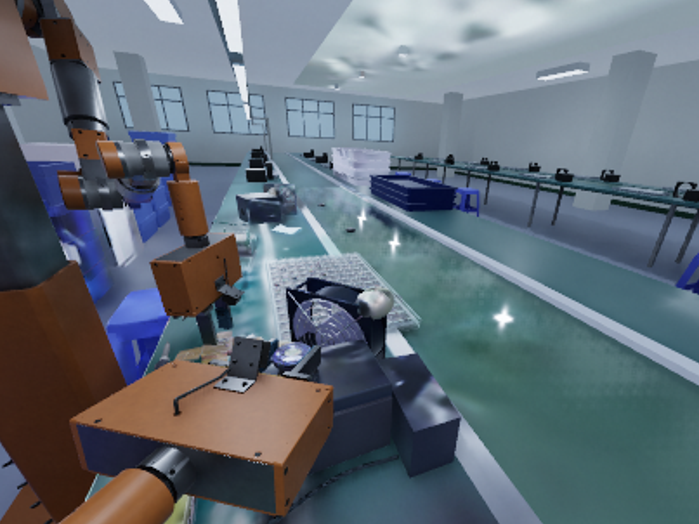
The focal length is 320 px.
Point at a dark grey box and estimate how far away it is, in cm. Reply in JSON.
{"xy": [420, 439], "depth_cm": 35.9}
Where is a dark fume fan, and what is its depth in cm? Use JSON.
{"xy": [333, 332], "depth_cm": 48.7}
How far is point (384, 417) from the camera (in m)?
0.392
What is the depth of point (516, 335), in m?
0.718
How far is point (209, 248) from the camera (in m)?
0.508
